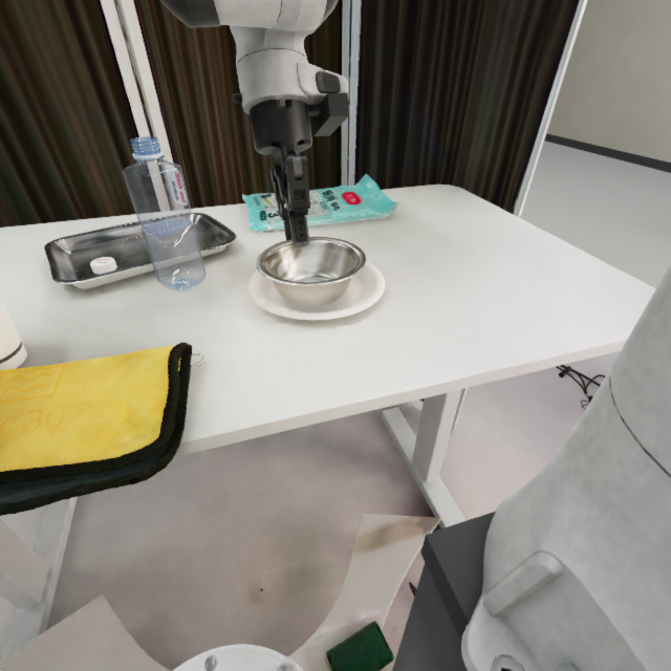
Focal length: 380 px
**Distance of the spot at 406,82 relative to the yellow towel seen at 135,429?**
91.0 centimeters.

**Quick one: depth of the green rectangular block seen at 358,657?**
67.3 centimeters.

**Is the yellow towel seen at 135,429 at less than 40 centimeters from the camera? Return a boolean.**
True

